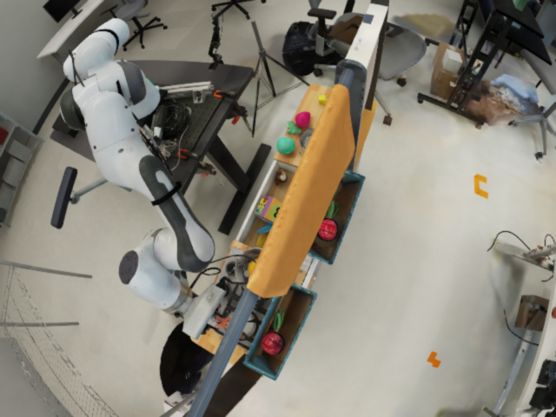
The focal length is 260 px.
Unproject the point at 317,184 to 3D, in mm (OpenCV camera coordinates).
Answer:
(57, -35, 369)

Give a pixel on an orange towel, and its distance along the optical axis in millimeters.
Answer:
(272,278), 317 millimeters

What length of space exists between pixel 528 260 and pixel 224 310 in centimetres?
180.5

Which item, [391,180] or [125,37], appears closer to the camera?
[125,37]

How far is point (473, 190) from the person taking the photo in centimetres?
130.4

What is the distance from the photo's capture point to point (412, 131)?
148.5cm

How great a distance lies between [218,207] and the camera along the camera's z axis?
5.099 ft

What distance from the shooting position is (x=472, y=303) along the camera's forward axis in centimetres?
112.4

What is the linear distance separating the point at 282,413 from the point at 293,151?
137.8 centimetres

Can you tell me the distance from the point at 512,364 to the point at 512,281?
564 mm

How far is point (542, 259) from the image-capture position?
1.042m

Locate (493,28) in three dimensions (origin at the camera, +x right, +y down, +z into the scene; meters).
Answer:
(1.106, -0.923, 0.750)

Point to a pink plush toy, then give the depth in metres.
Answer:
(300, 118), 0.922 metres

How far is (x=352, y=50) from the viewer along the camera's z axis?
17.79 inches

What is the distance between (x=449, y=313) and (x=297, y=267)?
1.265 metres

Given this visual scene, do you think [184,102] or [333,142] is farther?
[184,102]

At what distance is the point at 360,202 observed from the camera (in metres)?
1.415

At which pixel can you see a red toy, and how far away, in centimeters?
[272,340], 60.3 centimeters

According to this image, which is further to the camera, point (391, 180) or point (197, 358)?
point (391, 180)

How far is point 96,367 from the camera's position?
1.365 metres
